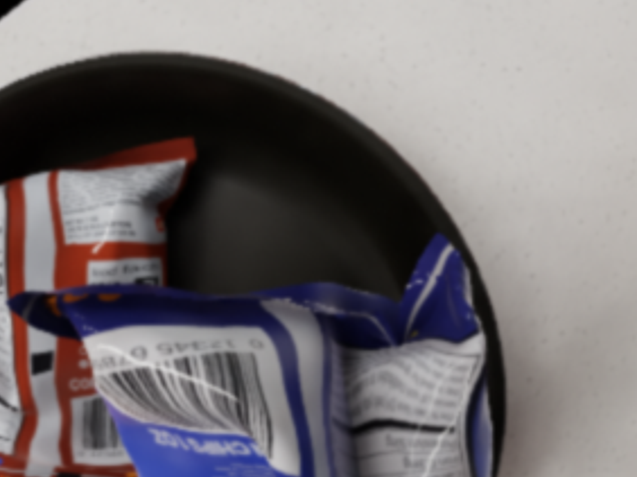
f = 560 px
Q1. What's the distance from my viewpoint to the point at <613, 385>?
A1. roughly 27 centimetres

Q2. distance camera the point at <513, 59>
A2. roughly 27 centimetres

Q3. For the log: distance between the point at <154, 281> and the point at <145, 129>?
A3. roughly 7 centimetres

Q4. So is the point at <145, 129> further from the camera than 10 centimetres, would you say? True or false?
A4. true

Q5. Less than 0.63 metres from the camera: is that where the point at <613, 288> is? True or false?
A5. true

